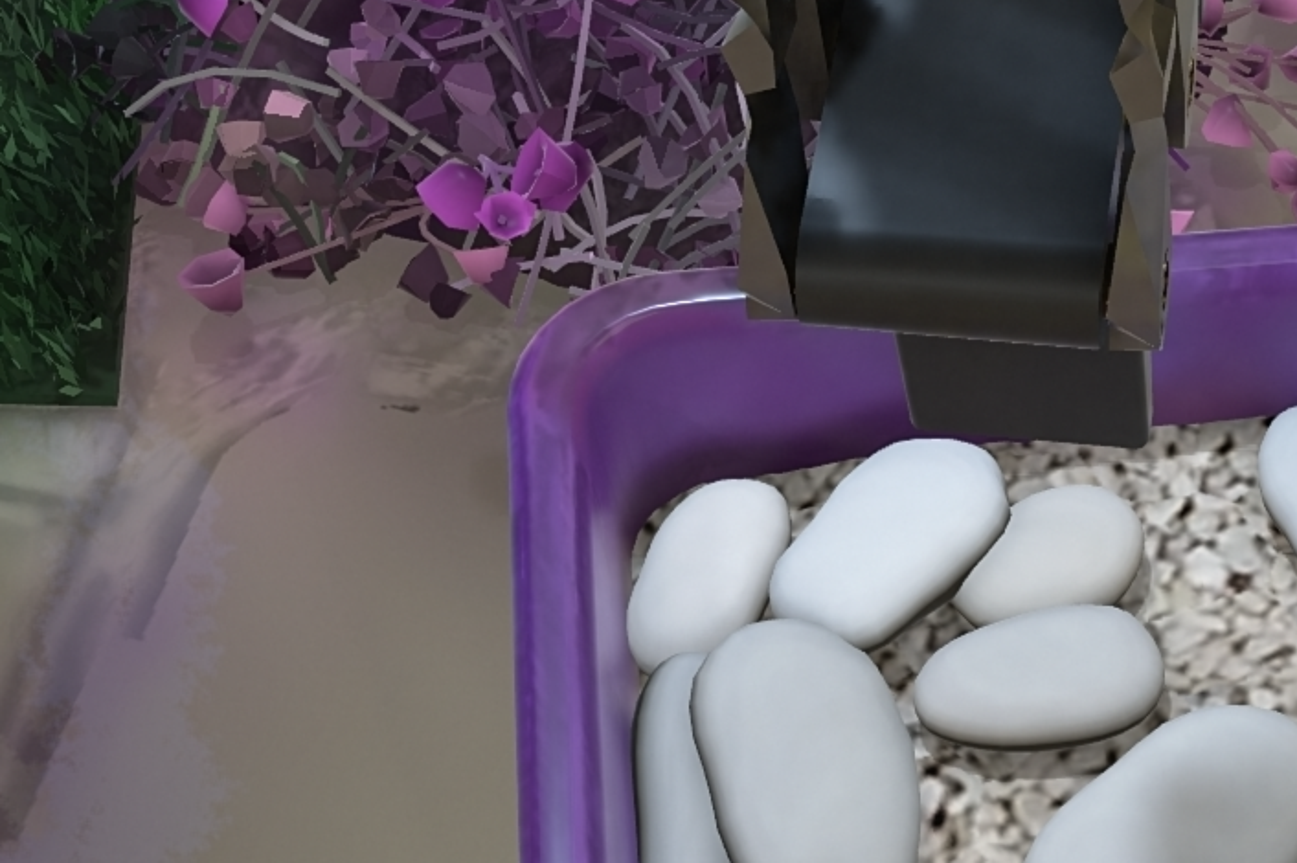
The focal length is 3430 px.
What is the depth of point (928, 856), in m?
0.44
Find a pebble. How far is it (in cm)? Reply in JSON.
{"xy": [847, 779], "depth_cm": 43.4}
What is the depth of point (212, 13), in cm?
51.6
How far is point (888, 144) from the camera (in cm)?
26.9
